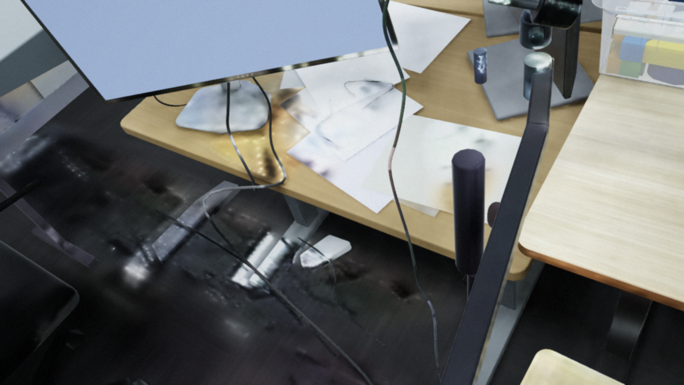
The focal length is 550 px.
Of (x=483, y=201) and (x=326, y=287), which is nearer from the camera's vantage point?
(x=483, y=201)

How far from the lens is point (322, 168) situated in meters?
1.13

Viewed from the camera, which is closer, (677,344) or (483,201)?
(483,201)

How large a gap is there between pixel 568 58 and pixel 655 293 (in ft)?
1.17

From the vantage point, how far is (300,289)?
183.4cm

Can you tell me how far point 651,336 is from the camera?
148.2 centimetres

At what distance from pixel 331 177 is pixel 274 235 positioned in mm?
943

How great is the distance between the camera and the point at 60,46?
3.617 ft

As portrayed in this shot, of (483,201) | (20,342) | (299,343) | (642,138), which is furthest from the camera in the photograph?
(299,343)

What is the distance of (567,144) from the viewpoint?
0.81m

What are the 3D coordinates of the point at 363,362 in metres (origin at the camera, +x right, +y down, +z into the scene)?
(0.062, 0.499, 1.617)

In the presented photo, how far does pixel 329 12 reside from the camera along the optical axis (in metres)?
0.99

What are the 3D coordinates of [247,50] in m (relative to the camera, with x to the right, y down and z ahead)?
(-0.182, -0.272, 1.055)

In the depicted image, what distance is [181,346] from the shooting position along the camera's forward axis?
1791 mm

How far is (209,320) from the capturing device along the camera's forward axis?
72.22 inches

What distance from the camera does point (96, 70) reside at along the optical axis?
44.33 inches

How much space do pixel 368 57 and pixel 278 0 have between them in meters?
0.40

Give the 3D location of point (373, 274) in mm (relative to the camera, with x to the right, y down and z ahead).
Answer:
(104, 267, 1807)

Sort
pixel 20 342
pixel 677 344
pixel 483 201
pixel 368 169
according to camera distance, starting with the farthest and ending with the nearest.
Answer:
pixel 677 344 > pixel 20 342 > pixel 368 169 > pixel 483 201

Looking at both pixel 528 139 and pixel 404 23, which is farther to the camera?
pixel 404 23

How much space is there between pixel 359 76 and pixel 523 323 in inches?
33.67

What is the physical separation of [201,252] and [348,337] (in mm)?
681

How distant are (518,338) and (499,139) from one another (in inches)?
28.86
